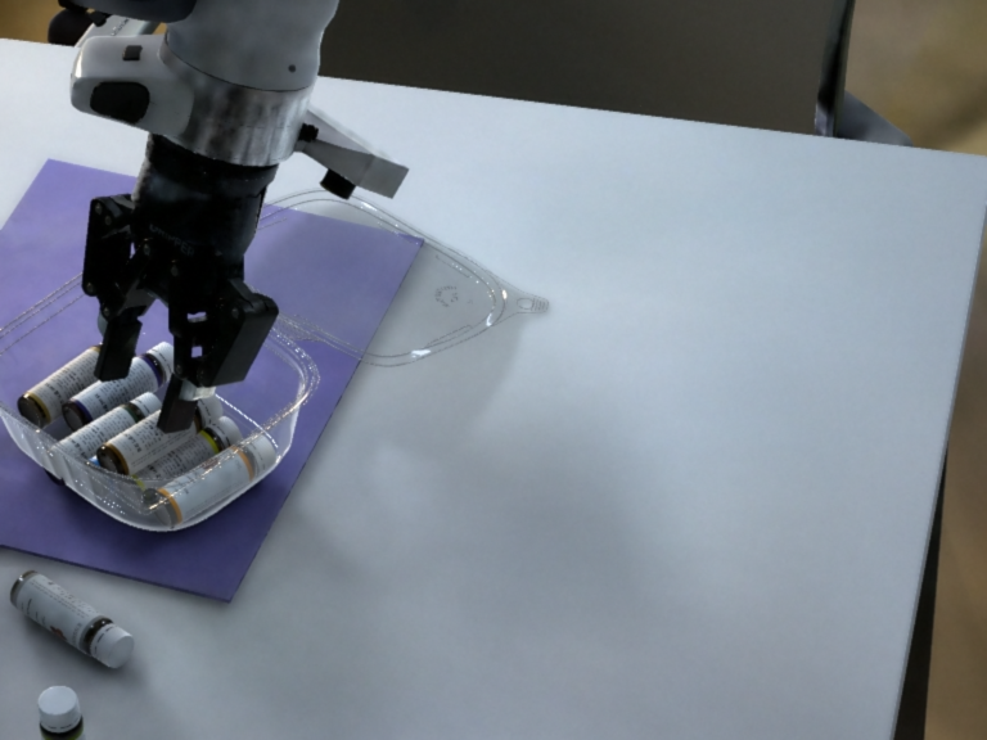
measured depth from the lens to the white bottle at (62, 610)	2.1m
